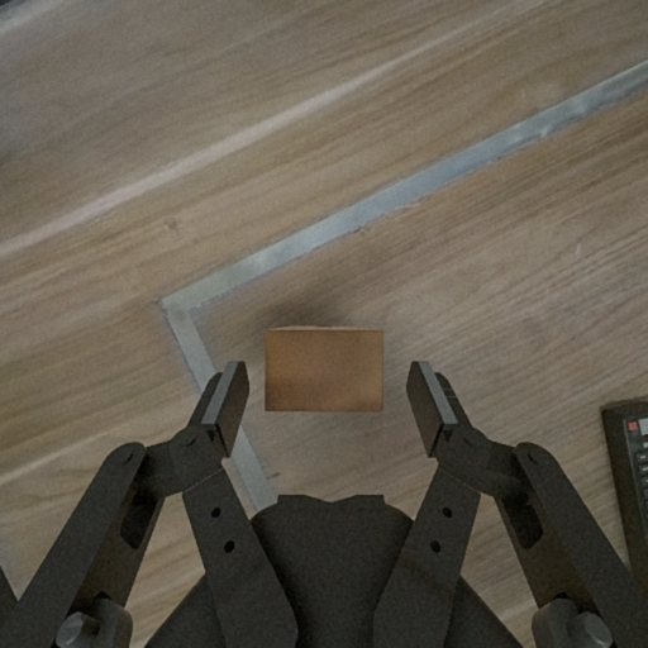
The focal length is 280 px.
Measure how much further back the spot at (125,53) is relative to the orange brown block at pixel (313,373). A rough figure will do. Tell me briefly. Estimated 0.10 meters.
distance from camera to the spot at (179,12)? A rough figure will do. Tell me briefly. It's 0.22 meters away.
Camera-to-spot at (25,390) range? A rough figure will do. Tell me briefly. I'd say 0.22 meters.
What's the camera depth reading for the spot at (355,81)? A rough figure will do. Tell me briefly. 0.22 meters.
I'd like the distance from the camera to the spot at (591,261). A rough figure will do. Tell me briefly. I'd say 0.23 meters.
